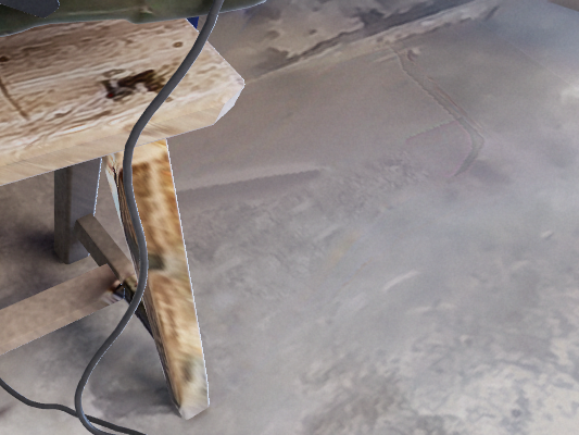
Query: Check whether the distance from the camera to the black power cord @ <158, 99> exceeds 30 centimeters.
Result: Yep.
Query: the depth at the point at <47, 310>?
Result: Somewhere near 79.5 centimeters.
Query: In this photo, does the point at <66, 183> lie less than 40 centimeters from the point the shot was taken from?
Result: Nope.
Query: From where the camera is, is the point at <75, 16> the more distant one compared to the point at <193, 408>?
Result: Nope.
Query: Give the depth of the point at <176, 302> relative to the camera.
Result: Somewhere near 73.4 centimeters.
